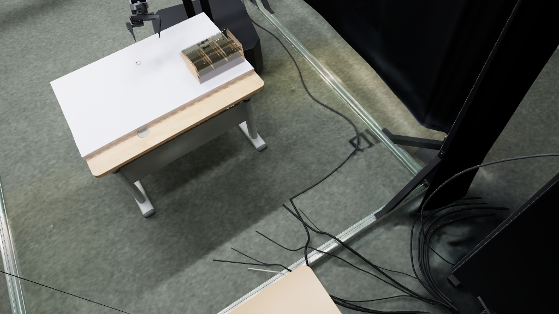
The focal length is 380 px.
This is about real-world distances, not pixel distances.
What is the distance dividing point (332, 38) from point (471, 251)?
169.9 cm

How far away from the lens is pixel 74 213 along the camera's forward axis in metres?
2.06

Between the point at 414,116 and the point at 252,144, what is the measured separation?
0.91 m

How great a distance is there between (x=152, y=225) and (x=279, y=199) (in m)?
0.68

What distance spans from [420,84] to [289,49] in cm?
103.0

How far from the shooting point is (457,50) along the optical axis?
1549 mm

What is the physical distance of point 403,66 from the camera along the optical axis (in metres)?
1.97

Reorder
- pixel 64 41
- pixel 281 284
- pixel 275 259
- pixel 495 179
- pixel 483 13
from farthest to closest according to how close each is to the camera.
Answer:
pixel 64 41, pixel 495 179, pixel 275 259, pixel 483 13, pixel 281 284

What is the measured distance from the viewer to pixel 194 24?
190.6 centimetres

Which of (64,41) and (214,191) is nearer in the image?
(214,191)

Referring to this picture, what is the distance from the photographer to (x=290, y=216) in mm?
1965

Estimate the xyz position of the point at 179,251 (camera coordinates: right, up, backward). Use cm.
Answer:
(-50.0, -47.3, -190.7)

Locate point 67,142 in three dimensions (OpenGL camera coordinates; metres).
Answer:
(-1.290, 0.091, -2.325)

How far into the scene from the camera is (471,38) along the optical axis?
1471 mm

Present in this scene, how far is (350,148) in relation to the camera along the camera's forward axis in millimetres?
2161

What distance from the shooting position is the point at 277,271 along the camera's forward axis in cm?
182.1

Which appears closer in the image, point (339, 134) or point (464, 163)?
point (464, 163)
